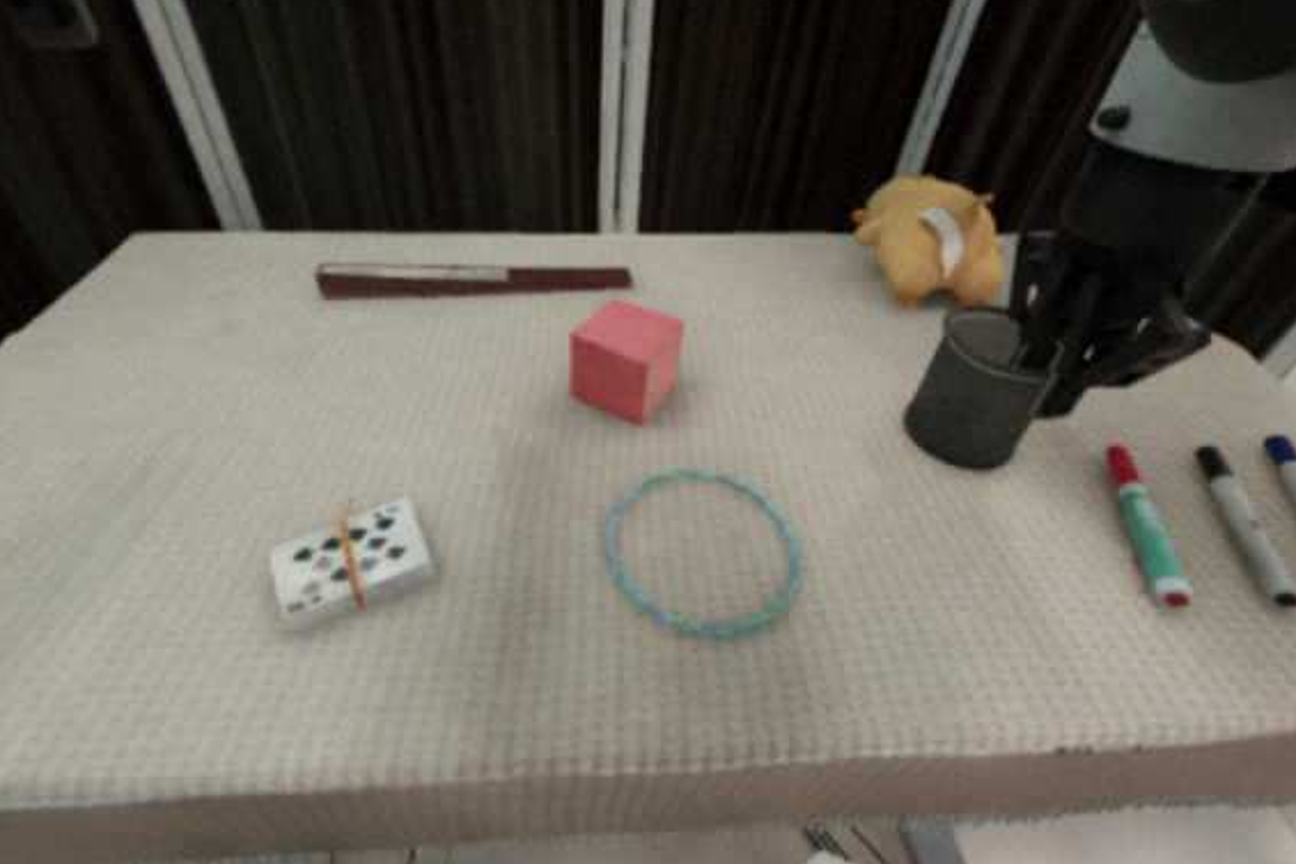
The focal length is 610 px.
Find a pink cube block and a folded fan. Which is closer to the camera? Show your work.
Pink cube block: at (638, 363), depth ≈ 46.1 cm
Folded fan: at (411, 283), depth ≈ 63.0 cm
Depths: 46.1 < 63.0
Closer to the camera: pink cube block
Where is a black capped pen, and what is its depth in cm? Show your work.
Position in the image: (1262, 558)
Edge pixels: (1218, 477), (1291, 607)
Size in the image = sqrt((1291 - 1218)^2 + (607 - 477)^2) = 149 px
Physical size ≈ 10.6 cm
Depth = focal length * physical size / size in the image = 610 * 10.6 / 149 = 43.4 cm
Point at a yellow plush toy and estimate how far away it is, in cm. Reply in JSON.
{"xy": [946, 228], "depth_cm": 60.8}
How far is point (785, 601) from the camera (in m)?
0.379
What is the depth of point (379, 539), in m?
0.388
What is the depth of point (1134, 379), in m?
0.358
